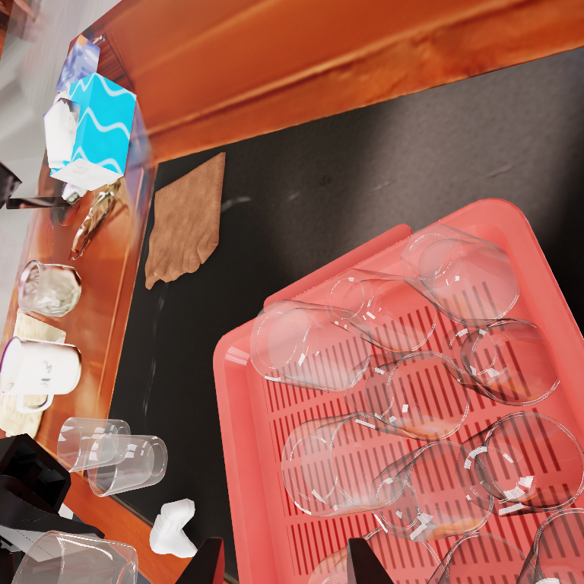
Input: Please tell me whether the blue tissue box at 84,118 or the brown cloth at 171,242 is farther from the camera.
Output: blue tissue box
Input: Camera-to-spot at pixel 249,462 range (cm)? Just the number.
Output: 32
Input: What is the true 3D distance from the blue tissue box at 84,118 to the brown cloth at 171,242 (cm)? Just the number.
Output: 24
